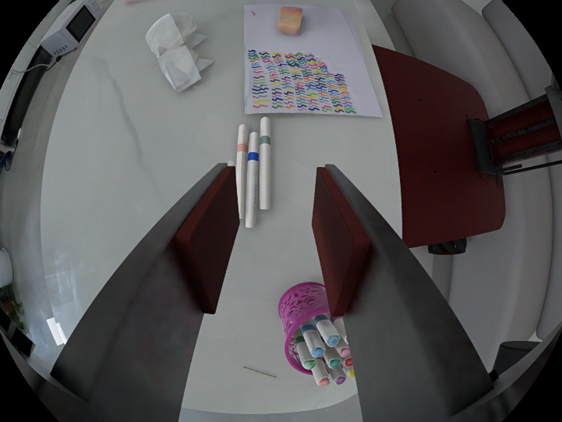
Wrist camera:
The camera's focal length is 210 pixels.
Operator: Distance of the paper sheets @ (321, 73) relative to the crumpled white tissue @ (178, 33)? Answer in cm. Return JSON.
Robot: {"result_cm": 24.5}
Operator: Distance of the surface at (266, 134) relative to the surface at (376, 55)? Answer in cm. Return JSON.
Robot: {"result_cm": 43.5}
Operator: Distance of the surface at (355, 104) relative to the surface at (501, 191)? Answer in cm. Return JSON.
Robot: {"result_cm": 67.2}
